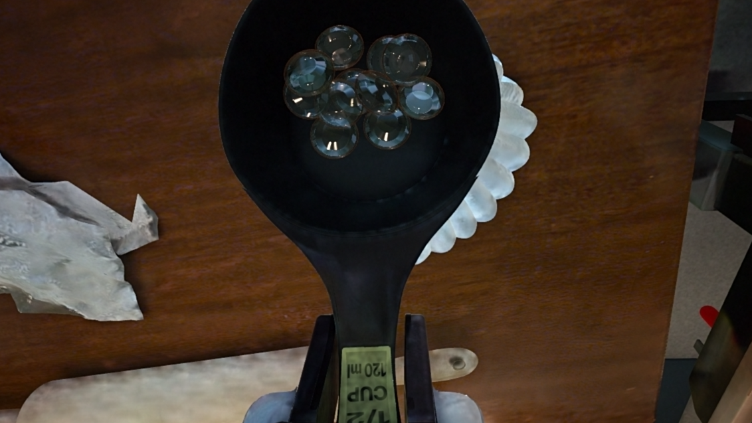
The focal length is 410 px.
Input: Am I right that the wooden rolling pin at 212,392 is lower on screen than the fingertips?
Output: Yes
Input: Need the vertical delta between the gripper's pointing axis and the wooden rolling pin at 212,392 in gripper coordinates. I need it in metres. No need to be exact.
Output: Down by 0.17 metres
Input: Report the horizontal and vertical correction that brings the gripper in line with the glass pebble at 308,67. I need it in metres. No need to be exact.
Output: Left by 0.02 metres / up by 0.08 metres
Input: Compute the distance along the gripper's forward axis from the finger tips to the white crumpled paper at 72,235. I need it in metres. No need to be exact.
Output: 0.13 metres
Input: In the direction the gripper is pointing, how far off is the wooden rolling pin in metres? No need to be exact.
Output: 0.11 metres
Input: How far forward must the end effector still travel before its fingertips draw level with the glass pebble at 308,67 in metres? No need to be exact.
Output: 0.04 metres
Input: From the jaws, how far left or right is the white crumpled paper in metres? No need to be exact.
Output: Left by 0.21 metres
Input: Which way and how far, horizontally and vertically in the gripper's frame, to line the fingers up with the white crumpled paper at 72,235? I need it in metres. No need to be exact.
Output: Left by 0.21 metres / down by 0.04 metres
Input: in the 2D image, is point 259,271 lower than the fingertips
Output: No
